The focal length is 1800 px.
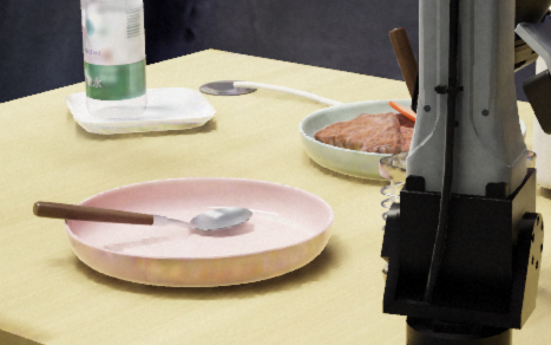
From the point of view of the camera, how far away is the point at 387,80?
1984mm

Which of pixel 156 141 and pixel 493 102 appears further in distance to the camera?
pixel 156 141

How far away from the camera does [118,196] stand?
58.64 inches

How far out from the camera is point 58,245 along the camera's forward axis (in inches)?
56.96

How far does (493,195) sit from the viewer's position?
102.4 centimetres

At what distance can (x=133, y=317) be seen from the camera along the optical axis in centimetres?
128.8

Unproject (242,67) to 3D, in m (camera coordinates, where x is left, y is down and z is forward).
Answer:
(0.038, -0.119, 2.057)

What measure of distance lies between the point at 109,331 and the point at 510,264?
13.58 inches

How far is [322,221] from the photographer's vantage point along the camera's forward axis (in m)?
1.441

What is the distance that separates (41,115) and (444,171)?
90.1 centimetres

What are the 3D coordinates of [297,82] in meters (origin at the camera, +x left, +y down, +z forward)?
(-0.025, -0.099, 1.985)

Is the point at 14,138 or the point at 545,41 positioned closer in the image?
the point at 545,41

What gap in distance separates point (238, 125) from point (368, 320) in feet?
1.835

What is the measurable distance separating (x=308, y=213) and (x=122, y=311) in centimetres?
22.8

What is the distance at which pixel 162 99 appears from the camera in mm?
1894

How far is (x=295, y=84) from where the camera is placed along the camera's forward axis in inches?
77.72
